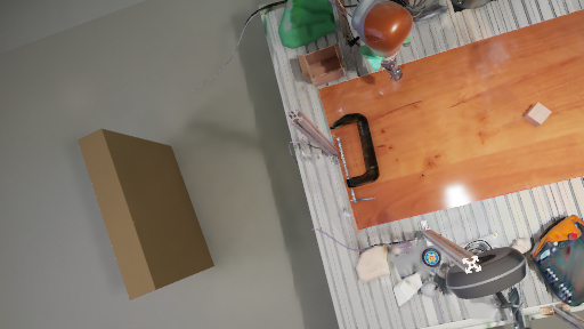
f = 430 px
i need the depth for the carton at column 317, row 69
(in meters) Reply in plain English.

About 1.81 m.

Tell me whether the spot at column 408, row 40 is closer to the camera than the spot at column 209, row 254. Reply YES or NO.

YES

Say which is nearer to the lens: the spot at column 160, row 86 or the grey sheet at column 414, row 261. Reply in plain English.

The grey sheet at column 414, row 261 is nearer the lens.

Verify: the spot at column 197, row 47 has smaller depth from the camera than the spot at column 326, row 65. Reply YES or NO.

NO

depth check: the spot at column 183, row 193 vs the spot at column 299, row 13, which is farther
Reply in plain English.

The spot at column 183, row 193, I'd say.

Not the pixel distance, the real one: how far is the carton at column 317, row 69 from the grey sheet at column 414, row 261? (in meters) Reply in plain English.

Straight line: 0.87 m.

